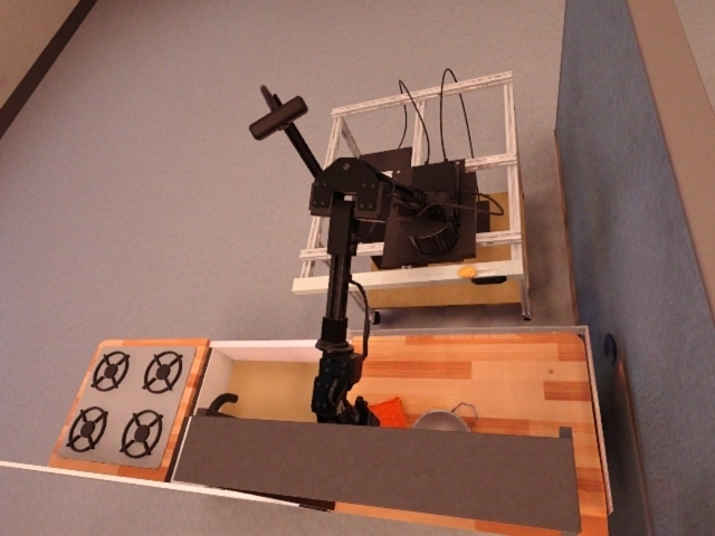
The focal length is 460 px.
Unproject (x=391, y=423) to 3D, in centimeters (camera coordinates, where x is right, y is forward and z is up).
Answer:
(5.6, 74.5, -25.4)

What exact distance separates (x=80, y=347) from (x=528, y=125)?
1.93 metres

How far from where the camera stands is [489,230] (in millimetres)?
1322

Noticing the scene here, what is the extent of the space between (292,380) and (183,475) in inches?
21.56

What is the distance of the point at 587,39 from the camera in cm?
89.8

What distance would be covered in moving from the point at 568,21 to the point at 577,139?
317 millimetres

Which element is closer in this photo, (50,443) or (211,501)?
(211,501)

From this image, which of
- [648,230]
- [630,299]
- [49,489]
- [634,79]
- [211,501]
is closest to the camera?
[648,230]

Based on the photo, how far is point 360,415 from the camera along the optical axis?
63.4cm

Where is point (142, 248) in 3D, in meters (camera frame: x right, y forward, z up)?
(-0.958, 2.038, 0.087)

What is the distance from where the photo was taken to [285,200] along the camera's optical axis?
1867 millimetres

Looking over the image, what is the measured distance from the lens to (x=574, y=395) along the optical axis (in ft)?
2.22

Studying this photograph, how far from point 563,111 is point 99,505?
6.048 ft

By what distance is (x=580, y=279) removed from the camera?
1106mm

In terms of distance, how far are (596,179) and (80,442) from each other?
3.801 ft

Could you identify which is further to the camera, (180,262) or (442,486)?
(180,262)

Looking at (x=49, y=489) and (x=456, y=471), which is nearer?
(x=456, y=471)

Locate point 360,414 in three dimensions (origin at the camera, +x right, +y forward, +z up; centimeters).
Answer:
(0.4, 63.5, -20.4)

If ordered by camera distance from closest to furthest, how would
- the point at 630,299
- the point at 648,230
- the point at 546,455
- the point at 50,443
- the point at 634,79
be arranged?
the point at 546,455
the point at 648,230
the point at 634,79
the point at 630,299
the point at 50,443

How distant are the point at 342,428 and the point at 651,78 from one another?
51.3cm

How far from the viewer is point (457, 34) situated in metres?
2.02

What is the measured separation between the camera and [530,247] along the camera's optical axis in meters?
1.38

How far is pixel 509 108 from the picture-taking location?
41.08 inches
